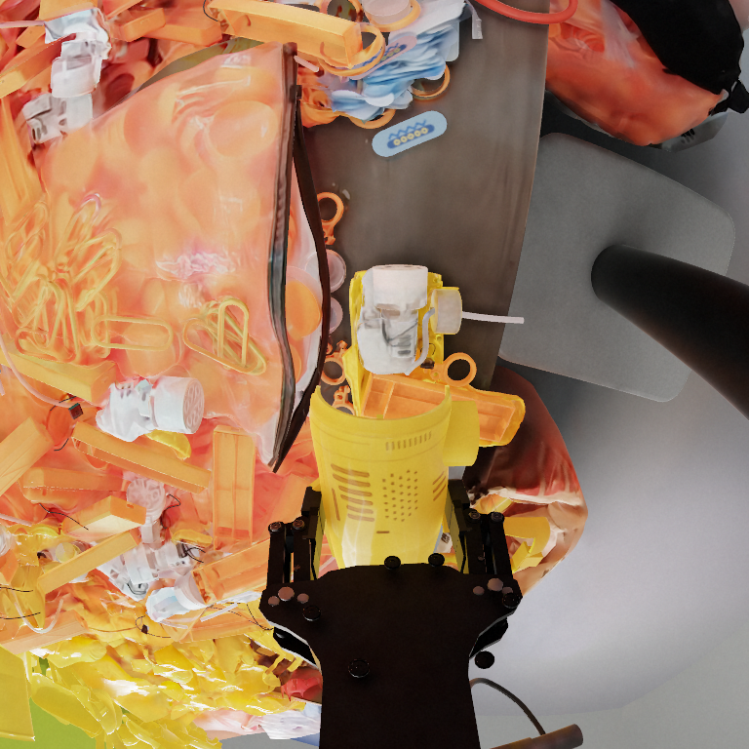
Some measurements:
<question>How far should I advance the hand so its fingertips are level with the translucent orange plastic bag at (65, 289), in centimeters? Return JSON.</question>
<answer>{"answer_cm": 3.0}</answer>
<question>distance left right from fingers to the translucent orange plastic bag at (65, 289), in centimeters? Return JSON. Use signs: + is left.</question>
<answer>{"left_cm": 18.2}</answer>
